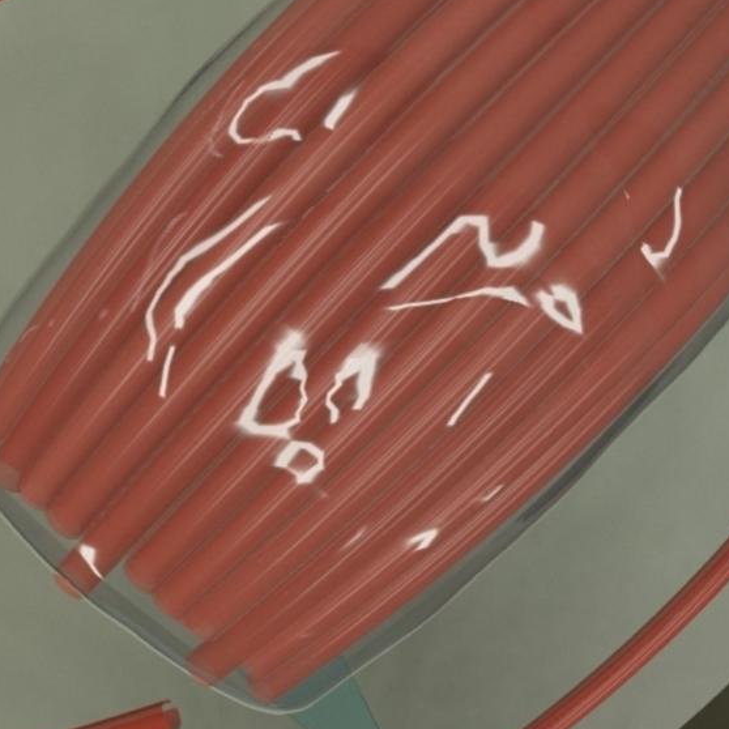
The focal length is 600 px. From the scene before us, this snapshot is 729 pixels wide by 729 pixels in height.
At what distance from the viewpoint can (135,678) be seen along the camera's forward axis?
82 millimetres

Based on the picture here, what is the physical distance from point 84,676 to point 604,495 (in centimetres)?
8.7

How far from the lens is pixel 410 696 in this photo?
3.47 inches

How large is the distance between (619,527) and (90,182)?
9.1 cm

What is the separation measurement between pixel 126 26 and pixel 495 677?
112mm

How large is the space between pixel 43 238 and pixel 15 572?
50 millimetres

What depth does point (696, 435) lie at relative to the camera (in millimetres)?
87

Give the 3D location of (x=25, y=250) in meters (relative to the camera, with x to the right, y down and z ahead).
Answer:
(-0.044, -0.016, 0.070)

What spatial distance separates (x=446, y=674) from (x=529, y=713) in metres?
0.021

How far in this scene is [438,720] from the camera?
90mm

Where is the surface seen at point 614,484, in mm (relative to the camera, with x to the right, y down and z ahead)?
(39, 18, 86)

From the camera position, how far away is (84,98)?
67 millimetres

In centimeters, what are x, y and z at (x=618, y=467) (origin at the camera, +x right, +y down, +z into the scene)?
(3.9, 1.5, 8.5)

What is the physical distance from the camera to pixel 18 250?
0.070 meters

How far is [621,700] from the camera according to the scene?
9.5 centimetres

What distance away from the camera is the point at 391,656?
3.39 inches

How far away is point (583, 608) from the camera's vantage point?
89mm
